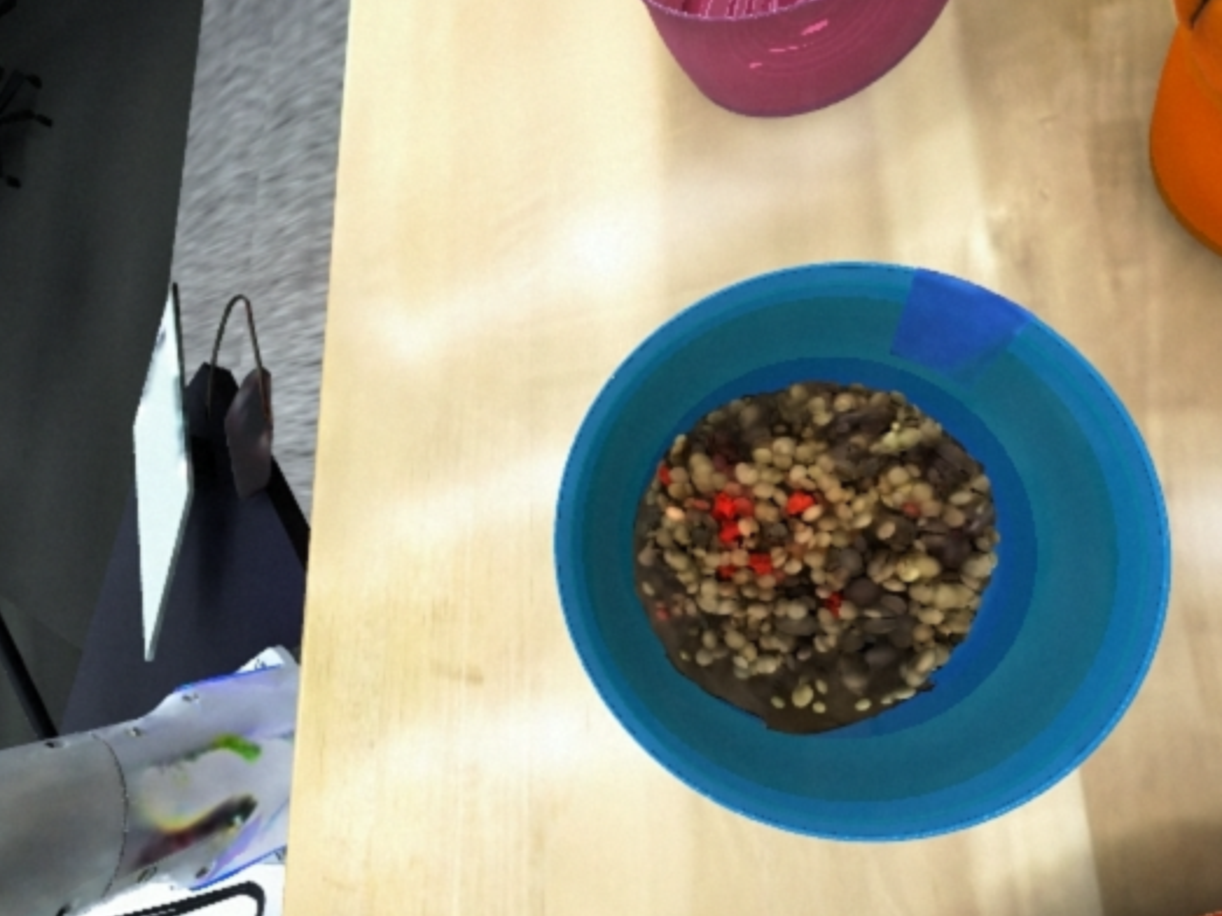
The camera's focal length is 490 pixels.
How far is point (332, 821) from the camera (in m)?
0.206
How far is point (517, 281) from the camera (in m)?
0.212
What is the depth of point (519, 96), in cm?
22.7
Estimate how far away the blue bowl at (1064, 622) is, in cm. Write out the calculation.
Real span ≈ 12.0 cm
Opposite edges: (862, 262), (862, 841)
Span in pixels = 841 - 262 = 579 px
Distance = focal length * real span / span in pixels = 490 * 12.0 / 579 = 10.2 cm
